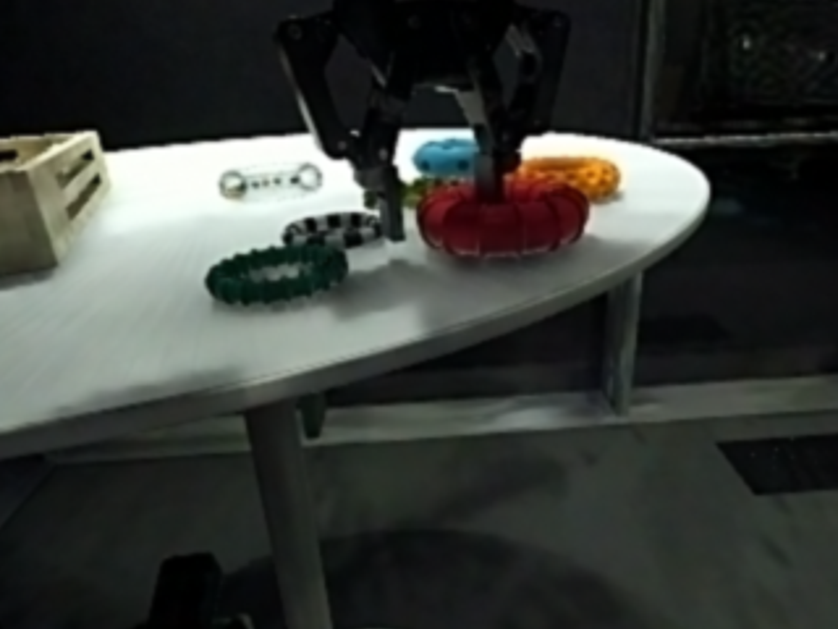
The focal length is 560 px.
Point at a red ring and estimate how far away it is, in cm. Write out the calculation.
Pixel: (527, 231)
Opposite edges: (416, 223), (588, 214)
Size in the image = √((588 - 416)² + (223 - 214)²) = 172 px
Physical size ≈ 9.0 cm
Distance from the camera = focal length · physical size / size in the image = 560 · 9.0 / 172 = 29.3 cm
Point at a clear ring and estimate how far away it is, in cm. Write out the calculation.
Pixel: (271, 182)
Opposite edges: (220, 187), (321, 177)
Size in the image = √((321 - 220)² + (187 - 177)²) = 101 px
Physical size ≈ 7.8 cm
Distance from the camera = focal length · physical size / size in the image = 560 · 7.8 / 101 = 43.2 cm
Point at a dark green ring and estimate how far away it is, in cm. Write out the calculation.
Pixel: (286, 289)
Opposite edges: (205, 285), (347, 265)
Size in the image = √((347 - 205)² + (285 - 265)²) = 143 px
Physical size ≈ 6.1 cm
Distance from the camera = focal length · physical size / size in the image = 560 · 6.1 / 143 = 23.9 cm
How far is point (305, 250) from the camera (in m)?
0.284
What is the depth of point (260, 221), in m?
0.391
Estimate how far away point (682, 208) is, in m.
0.364
